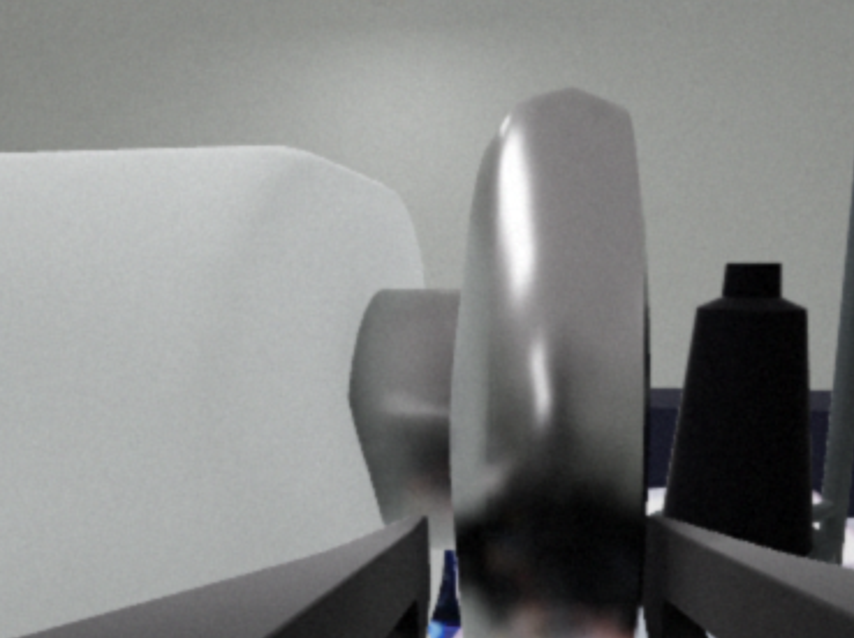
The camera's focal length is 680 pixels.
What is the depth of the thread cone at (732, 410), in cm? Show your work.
Physical size ≈ 5.6 cm
Edge pixels: (678, 410), (809, 410)
Apparent size = 809 - 678 = 131 px
Depth = focal length · physical size / apparent size = 680 · 5.6 / 131 = 29.1 cm
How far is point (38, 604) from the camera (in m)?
0.095
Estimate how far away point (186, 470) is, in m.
0.095
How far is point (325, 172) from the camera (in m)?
0.123
